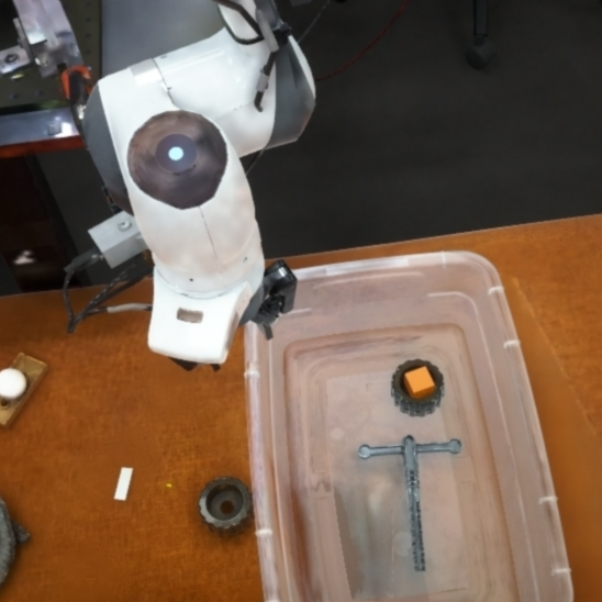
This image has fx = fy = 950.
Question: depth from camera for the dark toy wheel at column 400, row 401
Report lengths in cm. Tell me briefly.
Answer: Roughly 105.3 centimeters.

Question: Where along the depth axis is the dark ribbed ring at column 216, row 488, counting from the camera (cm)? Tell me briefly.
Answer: Around 102.4 centimeters.

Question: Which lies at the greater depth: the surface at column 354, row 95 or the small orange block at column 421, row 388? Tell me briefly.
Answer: The more distant is the surface at column 354, row 95.

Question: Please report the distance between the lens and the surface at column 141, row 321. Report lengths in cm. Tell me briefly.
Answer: Looks like 117.6 centimeters.

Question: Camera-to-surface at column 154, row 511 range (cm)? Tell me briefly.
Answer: Close to 104.4 centimeters.

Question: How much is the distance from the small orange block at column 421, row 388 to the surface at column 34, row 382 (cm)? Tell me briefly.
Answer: It's about 45.5 centimeters.

